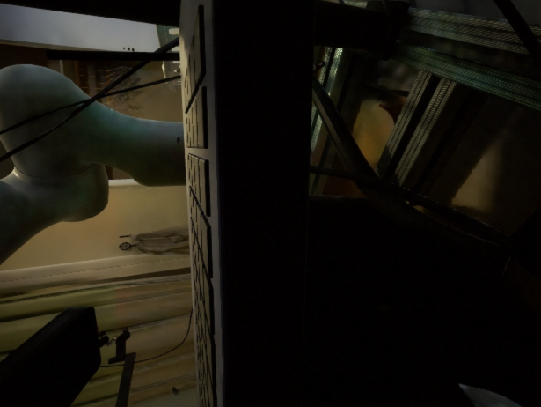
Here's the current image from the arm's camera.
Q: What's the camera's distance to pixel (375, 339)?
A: 81 millimeters
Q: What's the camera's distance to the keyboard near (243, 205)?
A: 63 millimeters
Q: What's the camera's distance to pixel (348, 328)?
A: 135 millimeters
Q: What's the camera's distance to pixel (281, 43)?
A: 60 millimeters
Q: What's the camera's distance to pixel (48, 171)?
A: 378 millimeters
